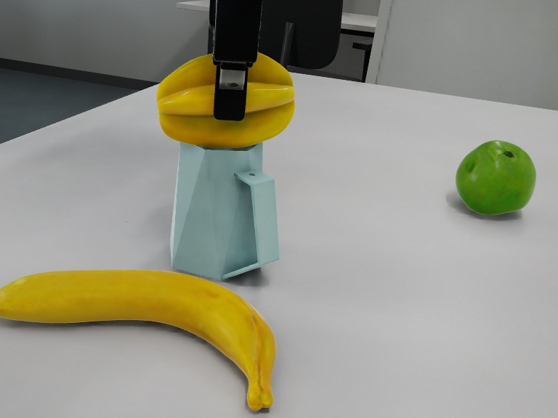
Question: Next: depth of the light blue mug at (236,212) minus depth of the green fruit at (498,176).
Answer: -16.5 cm

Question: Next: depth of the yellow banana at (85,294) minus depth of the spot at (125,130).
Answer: -42.8 cm

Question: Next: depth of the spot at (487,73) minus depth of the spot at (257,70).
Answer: 127.5 cm

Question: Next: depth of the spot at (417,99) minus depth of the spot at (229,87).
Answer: 80.8 cm

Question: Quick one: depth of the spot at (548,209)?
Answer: 68.4 cm

